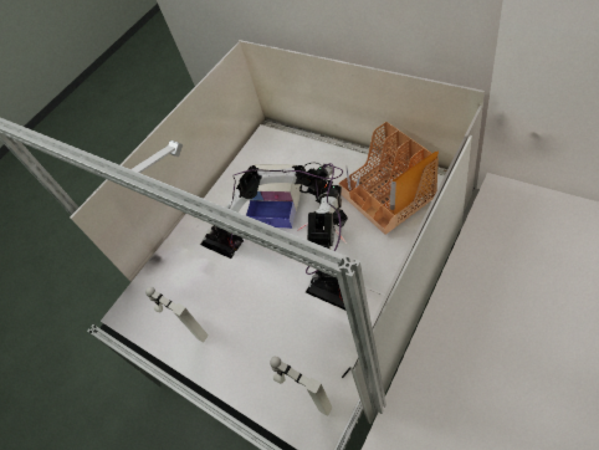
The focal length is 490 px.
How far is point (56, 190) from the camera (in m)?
1.994
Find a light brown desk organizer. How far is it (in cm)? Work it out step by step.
Location: (377, 215)
Opposite edges: (366, 217), (418, 143)
Apparent size = sqrt((418 - 366)^2 + (217 - 143)^2) = 90 px
Actual size ≈ 41.0 cm
Distance from the camera = focal length * actual size / apparent size = 490 * 41.0 / 90 = 223.2 cm
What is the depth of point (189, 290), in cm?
230.9
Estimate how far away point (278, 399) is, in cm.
190.3
